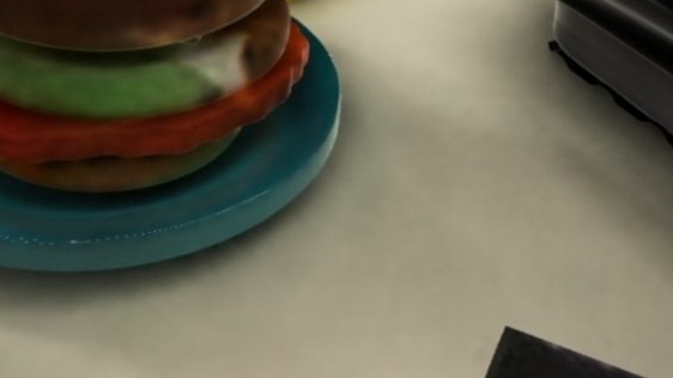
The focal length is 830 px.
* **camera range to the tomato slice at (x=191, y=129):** 14.2 cm
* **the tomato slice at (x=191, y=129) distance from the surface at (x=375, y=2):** 10.7 cm
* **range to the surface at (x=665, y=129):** 19.0 cm
